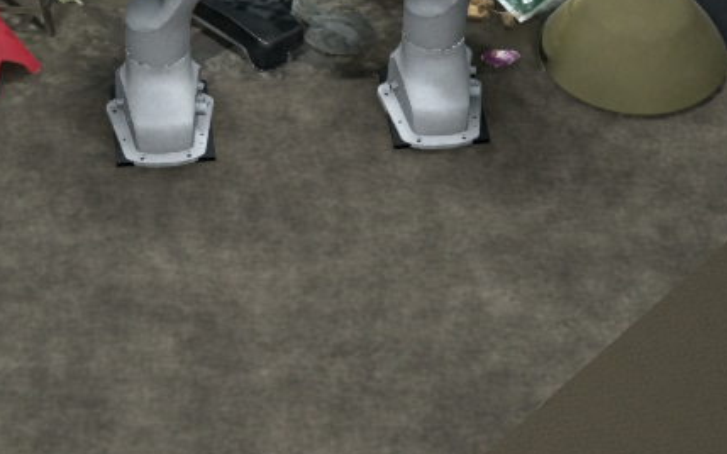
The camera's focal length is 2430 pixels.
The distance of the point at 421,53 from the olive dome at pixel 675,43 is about 1.5 ft.
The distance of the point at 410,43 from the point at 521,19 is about 1.1 ft.
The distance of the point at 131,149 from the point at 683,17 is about 3.3 ft.
